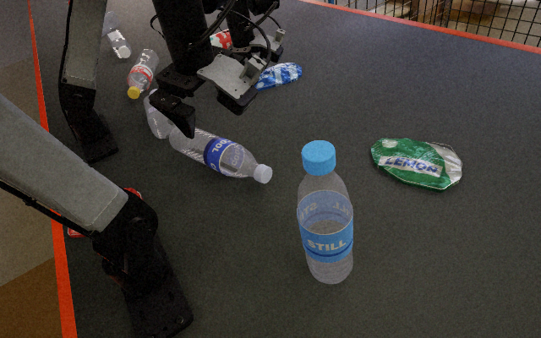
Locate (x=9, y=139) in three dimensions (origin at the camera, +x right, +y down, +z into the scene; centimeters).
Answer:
(-21.1, -2.4, 25.1)

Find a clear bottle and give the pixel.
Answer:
[206,148]

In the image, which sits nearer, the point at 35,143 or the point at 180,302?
the point at 35,143

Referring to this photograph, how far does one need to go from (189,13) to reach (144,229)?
0.851ft

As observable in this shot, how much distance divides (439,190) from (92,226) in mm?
461

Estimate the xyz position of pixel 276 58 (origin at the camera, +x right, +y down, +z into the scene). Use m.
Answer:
(0.015, -0.262, 0.737)

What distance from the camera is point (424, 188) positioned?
1.559ft

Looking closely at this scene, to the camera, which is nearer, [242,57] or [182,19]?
[182,19]

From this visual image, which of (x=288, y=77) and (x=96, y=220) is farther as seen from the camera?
(x=288, y=77)

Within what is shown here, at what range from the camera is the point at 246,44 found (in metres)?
0.744

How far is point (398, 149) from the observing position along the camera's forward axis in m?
0.531

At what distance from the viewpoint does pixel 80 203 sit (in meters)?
0.312

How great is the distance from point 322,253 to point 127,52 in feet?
3.515

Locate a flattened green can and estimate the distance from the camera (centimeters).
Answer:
[431,176], 47.7 centimeters

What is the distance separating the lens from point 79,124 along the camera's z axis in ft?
2.281

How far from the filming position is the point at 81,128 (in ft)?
2.302

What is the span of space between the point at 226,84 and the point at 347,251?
0.253 m

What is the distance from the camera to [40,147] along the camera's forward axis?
0.272 meters

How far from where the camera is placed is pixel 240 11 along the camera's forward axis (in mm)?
694
